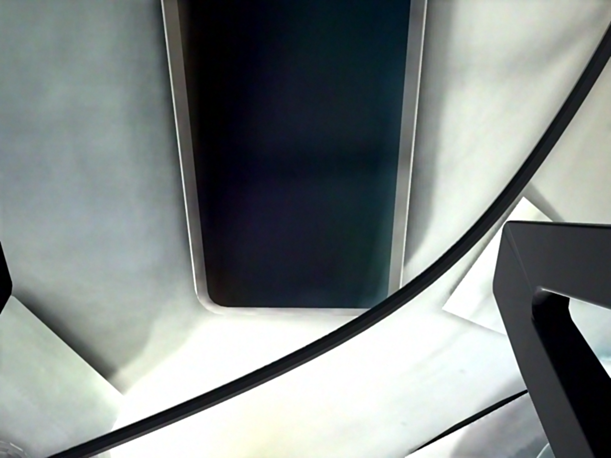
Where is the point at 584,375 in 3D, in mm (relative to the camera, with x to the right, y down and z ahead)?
(39, 20, 67)

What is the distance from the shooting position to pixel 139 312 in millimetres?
218

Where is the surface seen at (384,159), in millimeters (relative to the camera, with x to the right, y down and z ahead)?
(28, -25, 169)

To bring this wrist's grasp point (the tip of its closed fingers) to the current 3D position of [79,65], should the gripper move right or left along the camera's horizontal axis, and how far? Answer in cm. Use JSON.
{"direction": "left", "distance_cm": 7.2}

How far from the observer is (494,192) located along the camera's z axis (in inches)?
7.63

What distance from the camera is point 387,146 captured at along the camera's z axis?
0.167 meters

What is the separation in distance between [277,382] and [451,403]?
0.088 m

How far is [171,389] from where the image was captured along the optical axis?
0.237m

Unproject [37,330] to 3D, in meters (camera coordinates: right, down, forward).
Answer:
(-0.114, 0.043, 0.204)

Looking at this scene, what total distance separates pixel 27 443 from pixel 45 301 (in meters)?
0.064

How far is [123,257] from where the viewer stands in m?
0.206

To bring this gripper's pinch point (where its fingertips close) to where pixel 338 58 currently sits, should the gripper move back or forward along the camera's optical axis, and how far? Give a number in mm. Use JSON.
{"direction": "forward", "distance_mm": 68}

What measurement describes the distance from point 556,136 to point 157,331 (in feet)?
0.595

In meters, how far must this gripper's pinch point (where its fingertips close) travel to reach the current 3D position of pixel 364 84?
0.094

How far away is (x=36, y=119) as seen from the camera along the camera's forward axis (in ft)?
0.596

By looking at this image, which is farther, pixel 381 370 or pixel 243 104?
pixel 381 370

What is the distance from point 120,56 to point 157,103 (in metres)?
0.020

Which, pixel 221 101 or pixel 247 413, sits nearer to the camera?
pixel 221 101

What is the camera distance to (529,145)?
186 mm

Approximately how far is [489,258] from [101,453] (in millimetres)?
186

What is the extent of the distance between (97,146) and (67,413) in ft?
0.351

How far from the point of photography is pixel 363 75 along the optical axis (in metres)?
0.158

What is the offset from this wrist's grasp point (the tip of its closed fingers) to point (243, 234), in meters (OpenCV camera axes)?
(-0.014, -0.003, 0.094)

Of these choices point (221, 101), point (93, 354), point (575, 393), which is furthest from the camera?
point (93, 354)

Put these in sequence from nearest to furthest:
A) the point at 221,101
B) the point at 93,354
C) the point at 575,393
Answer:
1. the point at 575,393
2. the point at 221,101
3. the point at 93,354

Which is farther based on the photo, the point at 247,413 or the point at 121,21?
the point at 247,413

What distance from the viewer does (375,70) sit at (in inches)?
6.18
